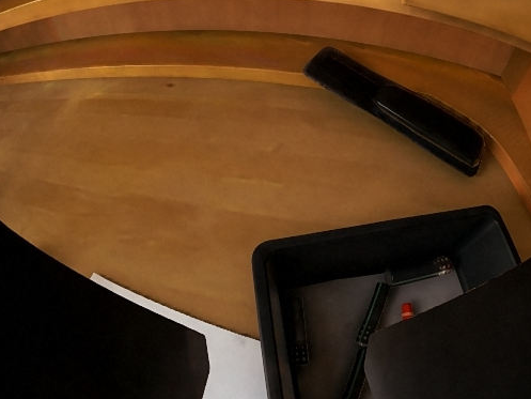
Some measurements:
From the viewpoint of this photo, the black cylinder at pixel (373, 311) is 18.8 centimetres away.
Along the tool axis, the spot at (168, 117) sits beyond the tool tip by 24.7 centimetres.
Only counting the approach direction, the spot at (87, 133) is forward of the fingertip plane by 23.9 centimetres.
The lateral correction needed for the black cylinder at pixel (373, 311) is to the right.
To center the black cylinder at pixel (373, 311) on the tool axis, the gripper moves 5.9 centimetres right and 5.9 centimetres down.
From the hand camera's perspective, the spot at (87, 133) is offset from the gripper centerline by 5.8 centimetres up.
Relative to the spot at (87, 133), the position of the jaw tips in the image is lower.
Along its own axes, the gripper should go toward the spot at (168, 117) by 11.3 centimetres left and 6.9 centimetres up.
